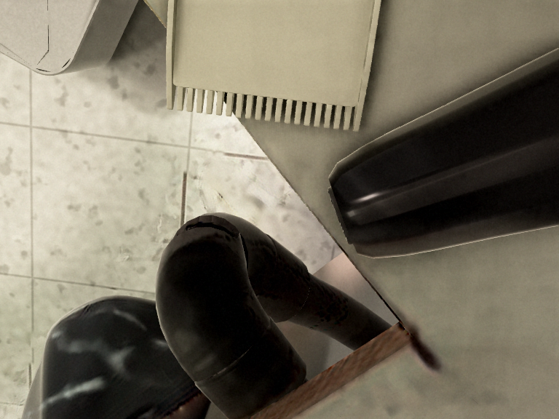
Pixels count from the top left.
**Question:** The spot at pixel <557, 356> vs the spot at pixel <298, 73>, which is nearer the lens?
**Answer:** The spot at pixel <298, 73>

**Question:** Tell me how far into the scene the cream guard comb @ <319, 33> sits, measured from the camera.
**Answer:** 131 mm

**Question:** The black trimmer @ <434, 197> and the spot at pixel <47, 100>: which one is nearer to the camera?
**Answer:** The black trimmer @ <434, 197>

